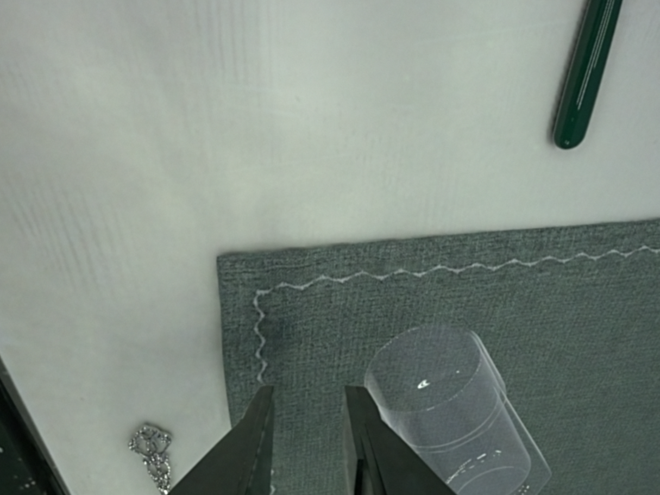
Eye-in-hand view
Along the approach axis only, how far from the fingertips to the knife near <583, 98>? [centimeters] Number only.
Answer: 6.5
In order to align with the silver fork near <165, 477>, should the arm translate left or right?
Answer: left
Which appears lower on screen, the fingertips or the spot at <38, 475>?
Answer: the spot at <38, 475>
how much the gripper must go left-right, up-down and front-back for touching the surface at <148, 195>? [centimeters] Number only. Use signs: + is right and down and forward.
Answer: (-7.4, -8.1, +5.1)
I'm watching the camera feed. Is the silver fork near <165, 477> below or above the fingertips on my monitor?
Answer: below
